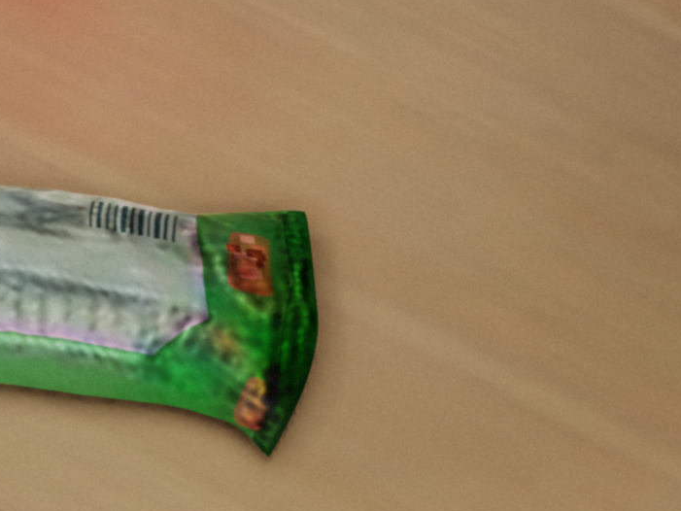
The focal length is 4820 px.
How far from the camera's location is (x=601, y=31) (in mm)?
1933

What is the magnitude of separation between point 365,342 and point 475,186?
0.09 m

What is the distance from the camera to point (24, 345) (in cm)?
179.1

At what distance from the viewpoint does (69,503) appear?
1.78 meters

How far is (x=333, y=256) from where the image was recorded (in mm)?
1858

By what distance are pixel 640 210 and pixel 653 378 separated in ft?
0.25

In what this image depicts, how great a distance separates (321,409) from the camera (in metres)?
1.82

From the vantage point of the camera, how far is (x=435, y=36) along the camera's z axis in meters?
1.92

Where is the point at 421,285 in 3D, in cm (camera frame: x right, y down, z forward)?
(3.1, 1.1, 185.5)

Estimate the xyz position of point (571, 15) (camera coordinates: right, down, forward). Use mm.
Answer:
(93, -96, 1936)

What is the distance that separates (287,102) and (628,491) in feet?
0.70

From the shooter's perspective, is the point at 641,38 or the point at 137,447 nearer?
the point at 137,447

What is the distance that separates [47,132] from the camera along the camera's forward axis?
187.6 cm

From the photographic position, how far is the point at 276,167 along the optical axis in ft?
6.16

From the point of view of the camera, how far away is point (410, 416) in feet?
5.98

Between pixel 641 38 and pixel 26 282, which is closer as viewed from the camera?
pixel 26 282

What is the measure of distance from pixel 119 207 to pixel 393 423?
0.13 meters

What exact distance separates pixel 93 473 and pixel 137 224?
0.10m

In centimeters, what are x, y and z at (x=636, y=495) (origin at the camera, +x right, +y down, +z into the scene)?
(11.1, 9.0, 181.4)

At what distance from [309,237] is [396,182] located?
5.4cm
